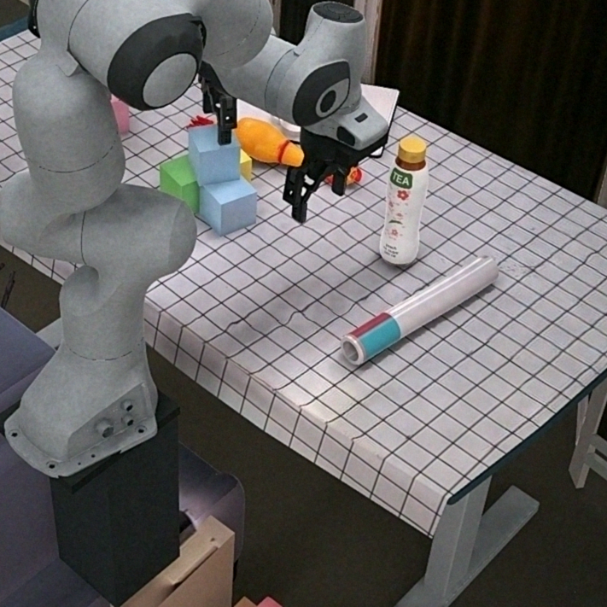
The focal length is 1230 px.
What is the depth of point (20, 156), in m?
2.211
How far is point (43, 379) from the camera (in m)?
1.678
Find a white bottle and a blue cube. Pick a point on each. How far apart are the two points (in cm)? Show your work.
White bottle: at (396, 248), depth ≈ 199.6 cm
Blue cube: at (217, 204), depth ≈ 202.8 cm
Offset in the image plane ≈ 30.2 cm
Depth offset = 202.8 - 199.6 = 3.2 cm
Distance = √(offset in the image plane² + depth offset²) = √(30.2² + 3.2²) = 30.4 cm
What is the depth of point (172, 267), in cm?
151.4
